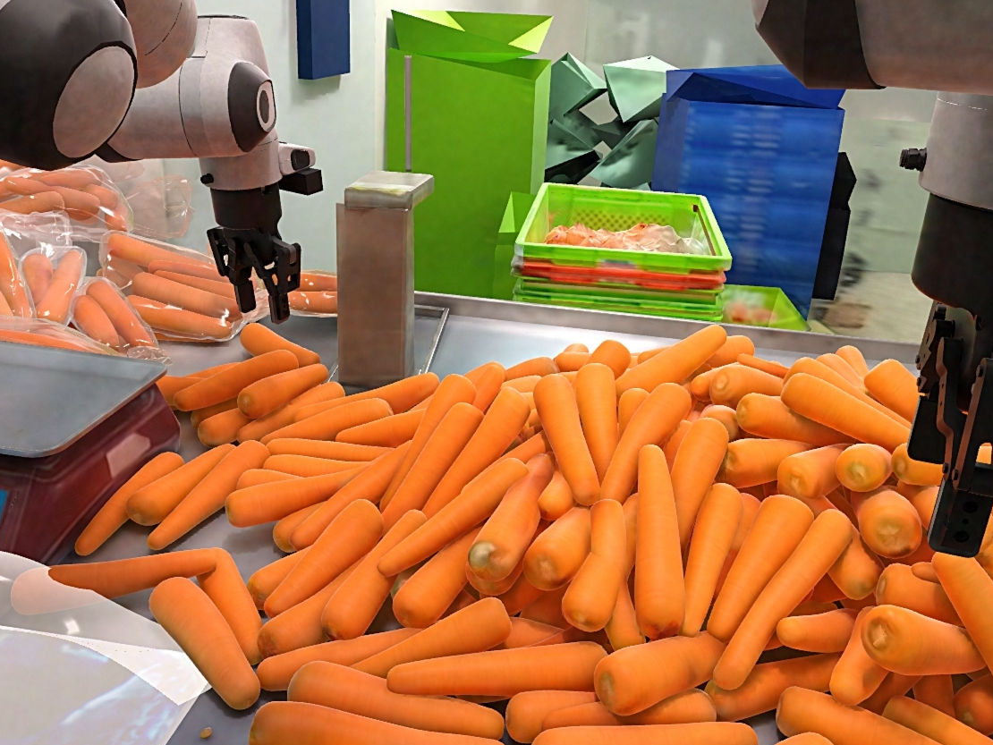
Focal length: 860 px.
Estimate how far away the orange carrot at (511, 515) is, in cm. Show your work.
Physical size: about 4.0 cm
Endpoints: (498, 506), (535, 531)
Size in pixels = sqrt((535 - 498)^2 + (531 - 506)^2) = 45 px
Distance = focal length * physical size / size in pixels = 860 * 4.0 / 45 = 76.4 cm
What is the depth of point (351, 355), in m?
1.254
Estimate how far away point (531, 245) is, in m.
1.641
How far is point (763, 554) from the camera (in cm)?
75.9
